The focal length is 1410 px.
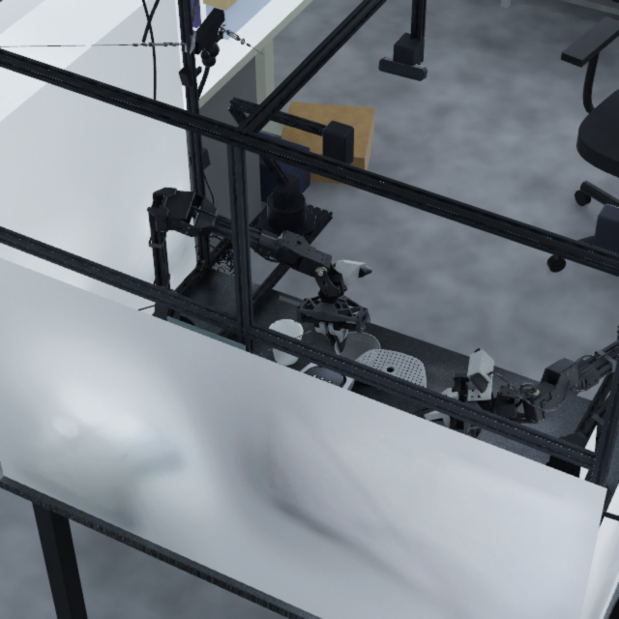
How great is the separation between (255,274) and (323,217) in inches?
40.17

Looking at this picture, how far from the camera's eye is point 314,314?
2.920 metres

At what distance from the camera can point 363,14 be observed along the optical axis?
224.1cm

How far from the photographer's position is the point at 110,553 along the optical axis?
3.672 meters

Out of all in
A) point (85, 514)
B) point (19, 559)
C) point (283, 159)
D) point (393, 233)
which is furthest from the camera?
point (393, 233)

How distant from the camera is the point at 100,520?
2810mm

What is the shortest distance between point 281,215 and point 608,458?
5.032 ft

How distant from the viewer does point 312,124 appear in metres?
3.236

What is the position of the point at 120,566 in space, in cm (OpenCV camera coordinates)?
(-49.0, 66.5, 364.2)

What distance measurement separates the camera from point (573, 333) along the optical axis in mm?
4275

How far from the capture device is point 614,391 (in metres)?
1.925

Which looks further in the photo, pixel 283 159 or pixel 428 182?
pixel 428 182

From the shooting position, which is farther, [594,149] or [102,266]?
[594,149]

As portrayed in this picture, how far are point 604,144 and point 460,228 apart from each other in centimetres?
64.4

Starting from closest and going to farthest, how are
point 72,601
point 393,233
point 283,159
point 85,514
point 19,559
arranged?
1. point 283,159
2. point 85,514
3. point 72,601
4. point 19,559
5. point 393,233

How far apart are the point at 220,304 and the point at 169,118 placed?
4.129 ft

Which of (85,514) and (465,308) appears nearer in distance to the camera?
(85,514)

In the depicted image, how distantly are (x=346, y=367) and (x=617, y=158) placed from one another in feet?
7.148

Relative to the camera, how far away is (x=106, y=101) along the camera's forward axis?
2092 mm

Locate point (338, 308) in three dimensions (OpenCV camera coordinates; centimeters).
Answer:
(6.1, -0.3, 291.7)

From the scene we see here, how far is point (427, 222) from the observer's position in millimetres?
4673

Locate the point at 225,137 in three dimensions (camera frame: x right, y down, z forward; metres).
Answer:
(-0.120, -0.246, 2.017)

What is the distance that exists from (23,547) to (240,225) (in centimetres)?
186.3
